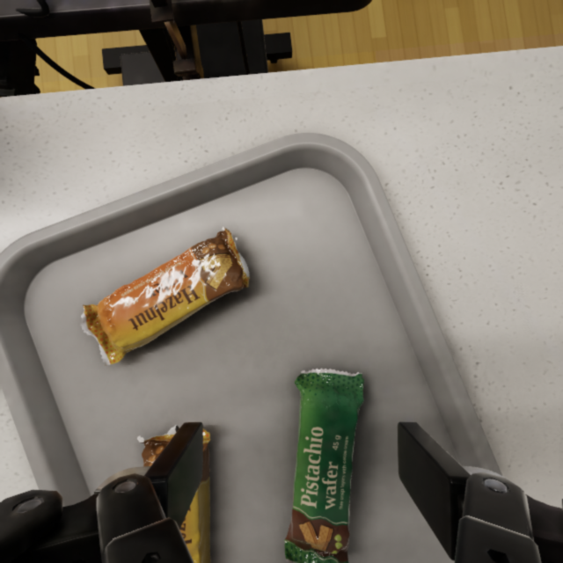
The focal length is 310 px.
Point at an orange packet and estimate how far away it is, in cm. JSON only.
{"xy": [146, 311], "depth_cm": 20.8}
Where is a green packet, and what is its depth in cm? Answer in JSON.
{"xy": [303, 541], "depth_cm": 20.5}
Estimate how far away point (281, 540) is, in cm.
22.9
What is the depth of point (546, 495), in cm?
23.8
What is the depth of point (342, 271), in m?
0.239
